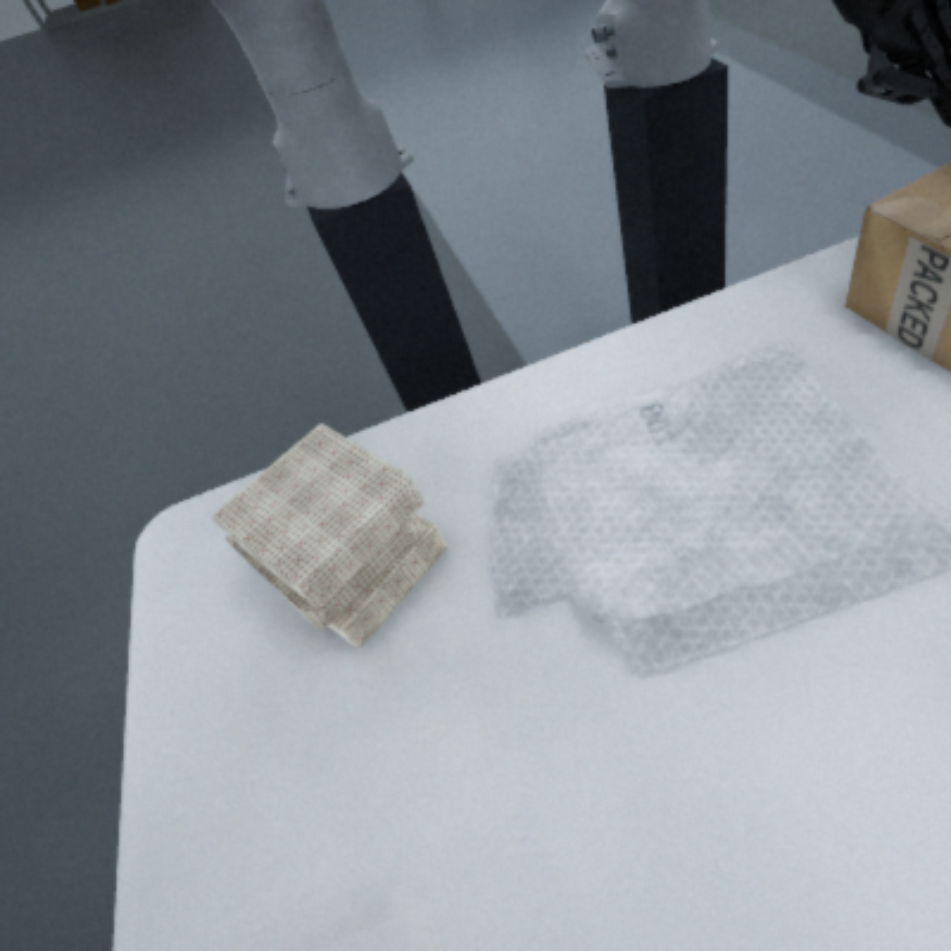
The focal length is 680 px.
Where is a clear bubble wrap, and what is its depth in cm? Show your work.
Position in the image: (662, 476)
Endpoints: (489, 566), (865, 437)
Size in the image = √((865 - 489)² + (566 - 437)²) = 398 px
True size ≈ 30.5 cm
Depth = focal length × true size / size in the image = 680 × 30.5 / 398 = 52.1 cm
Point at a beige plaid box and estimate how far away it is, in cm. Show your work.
Position in the image: (331, 486)
Endpoints: (261, 565), (372, 454)
Size in the image = √((372 - 261)² + (565 - 454)²) = 157 px
True size ≈ 10.3 cm
Depth = focal length × true size / size in the image = 680 × 10.3 / 157 = 44.6 cm
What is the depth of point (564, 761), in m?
0.422
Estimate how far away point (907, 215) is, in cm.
54.4
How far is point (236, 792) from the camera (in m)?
0.444
